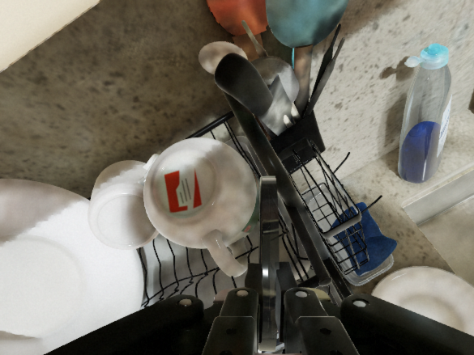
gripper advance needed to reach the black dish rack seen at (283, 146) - 10.3 inches
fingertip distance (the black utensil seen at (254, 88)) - 5.6 inches
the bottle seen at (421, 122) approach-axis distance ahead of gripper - 12.2 inches
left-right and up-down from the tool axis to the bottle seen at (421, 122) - right by 9.4 inches, then up by 4.6 inches
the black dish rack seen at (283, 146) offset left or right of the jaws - right by 1.1 inches
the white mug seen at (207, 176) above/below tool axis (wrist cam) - up by 1.8 inches
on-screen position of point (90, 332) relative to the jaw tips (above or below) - below
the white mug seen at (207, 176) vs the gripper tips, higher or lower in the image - higher
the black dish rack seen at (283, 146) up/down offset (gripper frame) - up by 3.1 inches
